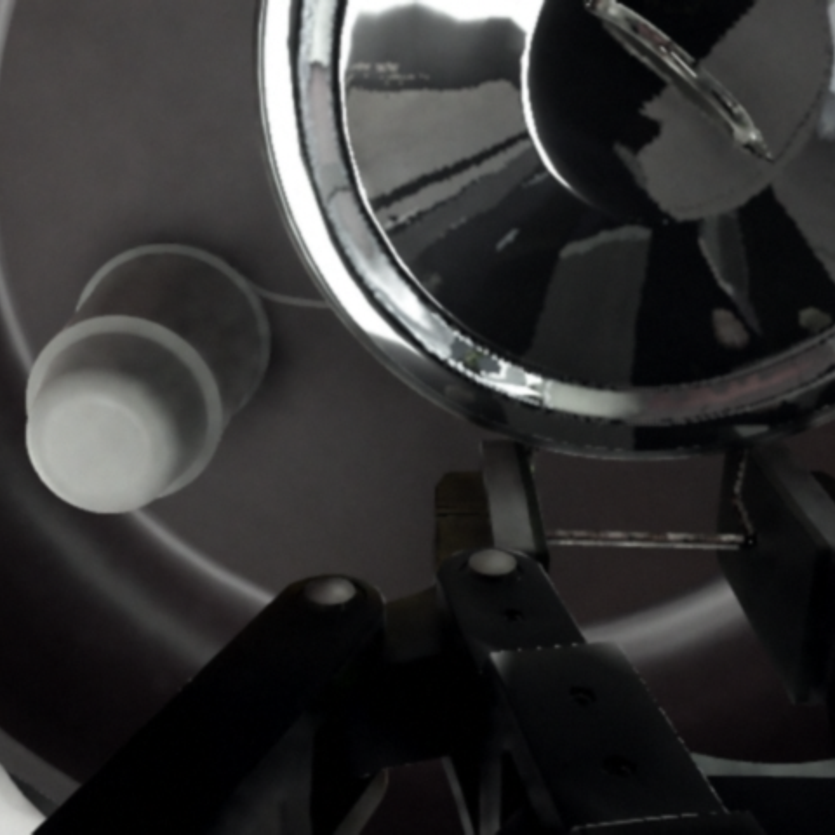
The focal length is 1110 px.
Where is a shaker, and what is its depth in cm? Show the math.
Position in the image: (160, 388)
Endpoints: (65, 327), (222, 431)
Apparent span = sqrt((222 - 65)**2 + (431 - 327)**2) = 188 px
True span ~ 3.6 cm
Depth = focal length * true span / apparent span = 1110 * 3.6 / 188 = 21.3 cm
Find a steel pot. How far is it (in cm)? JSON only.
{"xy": [614, 538], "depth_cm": 15.1}
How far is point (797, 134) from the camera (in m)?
0.132
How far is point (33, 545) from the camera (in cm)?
27.3
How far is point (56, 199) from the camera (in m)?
0.255
